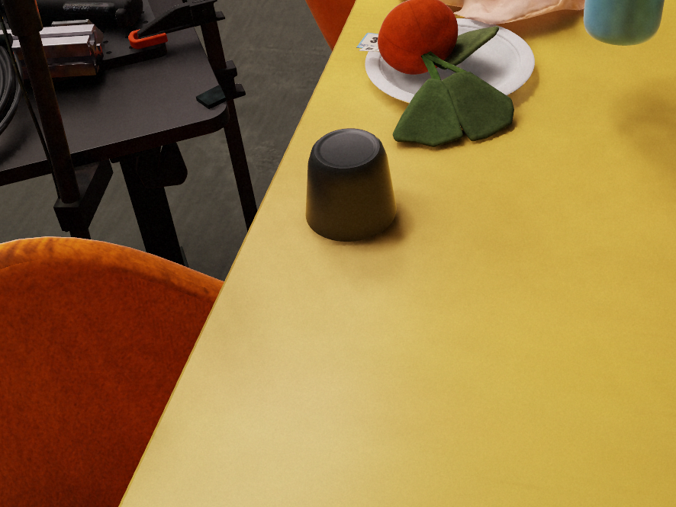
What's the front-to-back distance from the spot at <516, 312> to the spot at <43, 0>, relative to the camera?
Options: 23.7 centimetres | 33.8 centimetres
33.8 centimetres
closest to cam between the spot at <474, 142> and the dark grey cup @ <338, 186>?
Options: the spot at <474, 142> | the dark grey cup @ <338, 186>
the dark grey cup @ <338, 186>
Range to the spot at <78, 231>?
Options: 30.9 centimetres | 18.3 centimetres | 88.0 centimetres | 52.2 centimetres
88.0 centimetres
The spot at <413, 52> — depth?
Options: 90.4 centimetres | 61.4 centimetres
90.4 centimetres
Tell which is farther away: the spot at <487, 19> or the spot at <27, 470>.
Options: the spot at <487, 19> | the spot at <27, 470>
the spot at <487, 19>
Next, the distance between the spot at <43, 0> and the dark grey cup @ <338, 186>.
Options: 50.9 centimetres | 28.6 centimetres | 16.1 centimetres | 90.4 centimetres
50.9 centimetres
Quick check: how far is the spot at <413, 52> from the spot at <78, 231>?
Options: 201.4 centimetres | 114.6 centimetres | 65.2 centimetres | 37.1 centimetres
37.1 centimetres
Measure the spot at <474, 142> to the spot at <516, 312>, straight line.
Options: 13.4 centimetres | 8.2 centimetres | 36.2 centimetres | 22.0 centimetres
22.0 centimetres
